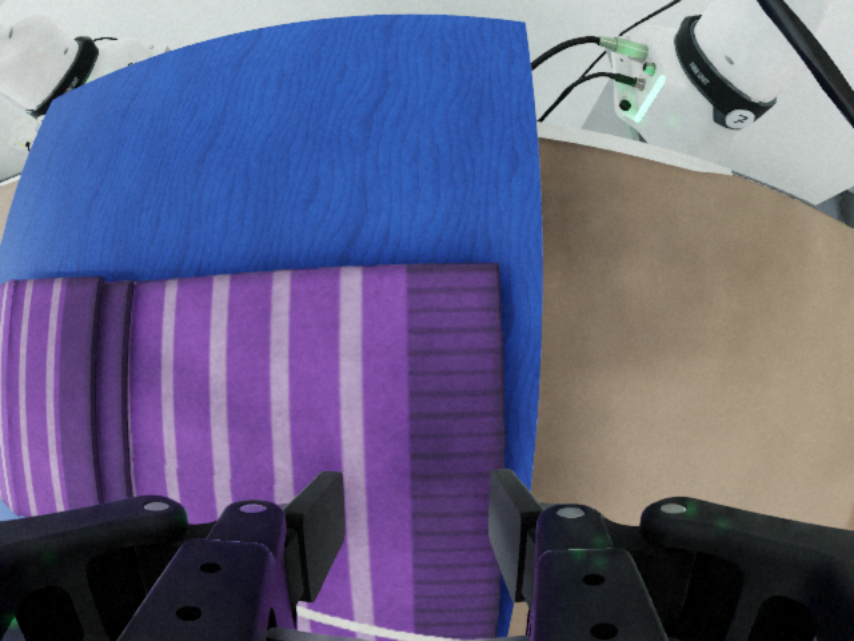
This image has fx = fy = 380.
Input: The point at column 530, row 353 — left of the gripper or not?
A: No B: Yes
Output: A
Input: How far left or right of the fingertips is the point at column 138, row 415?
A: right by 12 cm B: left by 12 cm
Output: B
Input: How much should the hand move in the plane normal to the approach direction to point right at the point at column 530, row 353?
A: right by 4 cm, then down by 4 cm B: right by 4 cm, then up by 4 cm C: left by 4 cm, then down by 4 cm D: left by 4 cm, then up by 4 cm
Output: B
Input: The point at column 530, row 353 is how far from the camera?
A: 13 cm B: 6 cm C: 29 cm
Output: A
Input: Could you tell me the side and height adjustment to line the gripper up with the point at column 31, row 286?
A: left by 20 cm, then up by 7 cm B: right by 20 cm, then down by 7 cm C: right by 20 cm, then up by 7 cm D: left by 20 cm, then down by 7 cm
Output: A
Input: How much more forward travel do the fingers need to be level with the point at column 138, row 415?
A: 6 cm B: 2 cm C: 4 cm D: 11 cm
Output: B
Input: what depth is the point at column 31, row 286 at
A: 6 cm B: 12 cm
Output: B
